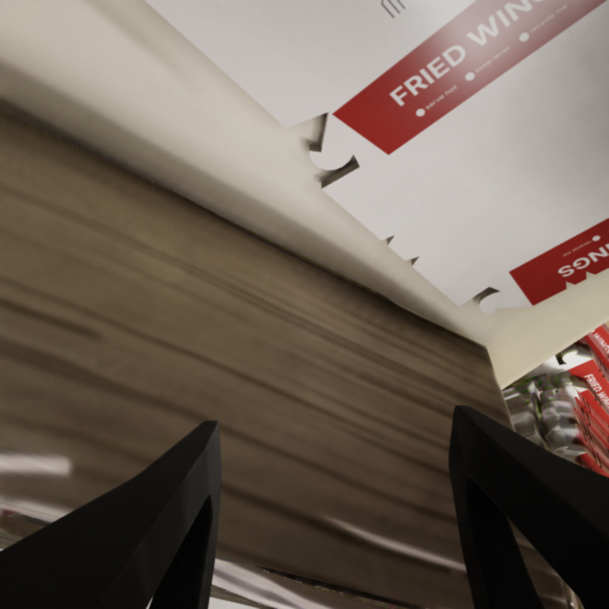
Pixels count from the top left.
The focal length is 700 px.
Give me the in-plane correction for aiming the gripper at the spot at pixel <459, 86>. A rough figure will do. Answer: right: 0.07 m and up: 0.03 m
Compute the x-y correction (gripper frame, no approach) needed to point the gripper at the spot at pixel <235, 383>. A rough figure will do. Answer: left: 0.04 m and down: 0.11 m
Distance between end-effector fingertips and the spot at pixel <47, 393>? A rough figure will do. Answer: 0.19 m
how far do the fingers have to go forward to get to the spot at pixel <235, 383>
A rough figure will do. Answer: 0.19 m
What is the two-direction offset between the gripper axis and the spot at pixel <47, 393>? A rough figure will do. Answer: left: 0.11 m and down: 0.07 m
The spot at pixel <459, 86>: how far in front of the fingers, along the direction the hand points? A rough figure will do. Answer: 0.26 m
